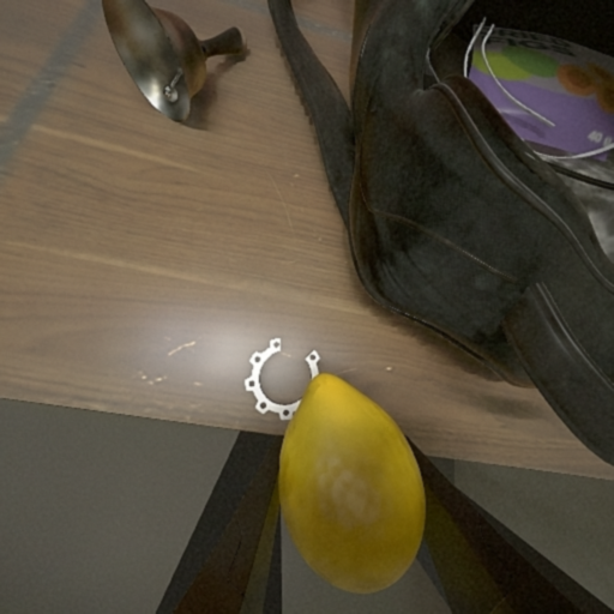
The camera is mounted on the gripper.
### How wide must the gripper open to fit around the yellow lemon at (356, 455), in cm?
about 5.4 centimeters

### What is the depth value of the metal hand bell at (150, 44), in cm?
about 18.0 centimeters

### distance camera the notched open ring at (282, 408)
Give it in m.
about 0.158 meters

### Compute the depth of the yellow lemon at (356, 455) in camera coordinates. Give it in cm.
about 7.1 centimeters

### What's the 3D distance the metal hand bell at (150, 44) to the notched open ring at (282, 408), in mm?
about 337 millimeters

